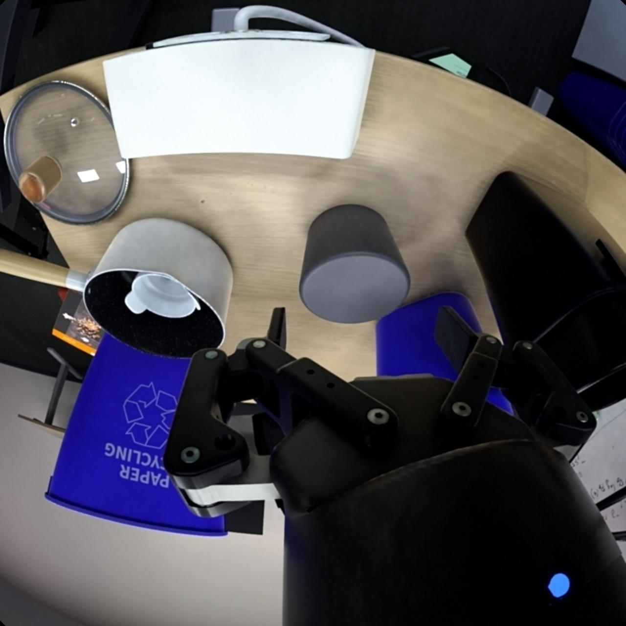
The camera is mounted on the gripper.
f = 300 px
1. How broad is the dark grey cup at pixel [349, 287]?
3.6 inches
2. what's the real distance the saucepan at pixel [206, 281] to the dark grey cup at pixel [349, 287]
5.2 inches
3. The glass pot lid — depth?
6.9 inches
